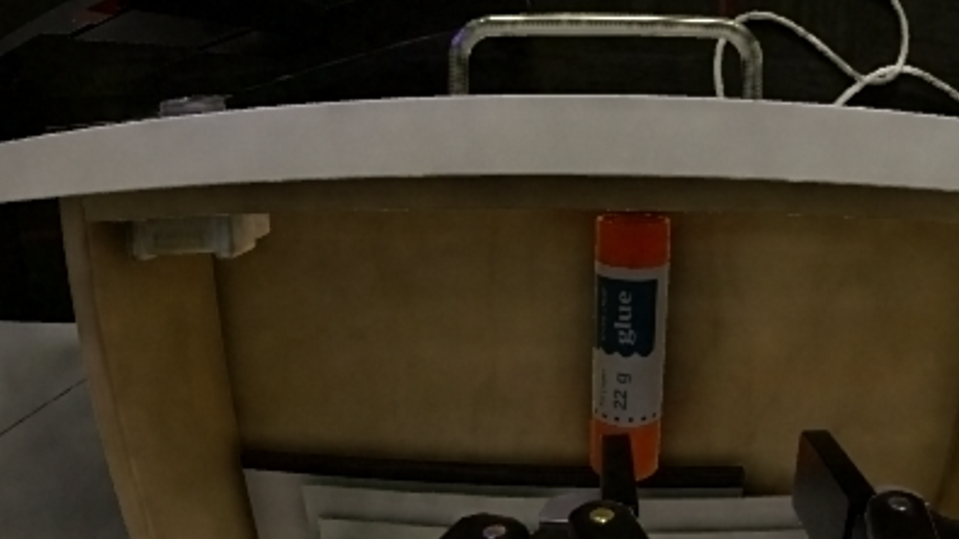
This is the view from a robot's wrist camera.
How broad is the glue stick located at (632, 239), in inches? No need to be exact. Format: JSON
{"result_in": 1}
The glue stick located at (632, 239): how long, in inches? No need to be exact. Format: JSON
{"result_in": 3}
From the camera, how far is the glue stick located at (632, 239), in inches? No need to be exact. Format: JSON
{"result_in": 10}
